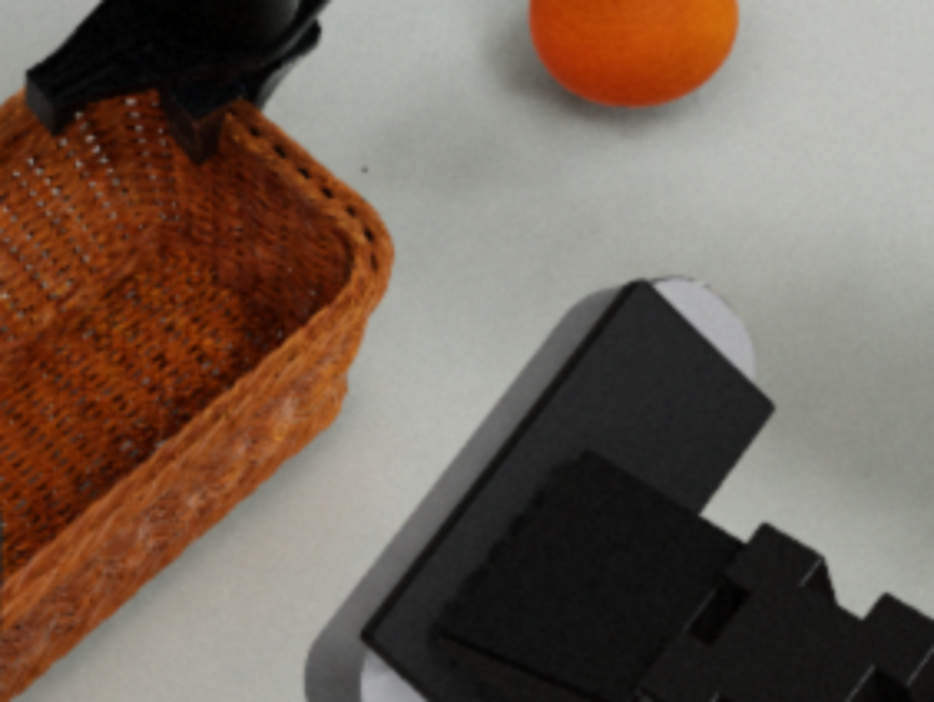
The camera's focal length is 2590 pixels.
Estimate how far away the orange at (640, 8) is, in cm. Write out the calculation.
Actual size: about 8.4 cm
Opposite edges: (529, 8), (738, 8)
Size in the image = 738 - 529 = 209 px
Depth = focal length * actual size / size in the image = 2590 * 8.4 / 209 = 104.1 cm
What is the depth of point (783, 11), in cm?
108.1
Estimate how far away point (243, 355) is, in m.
1.032
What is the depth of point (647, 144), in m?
1.061
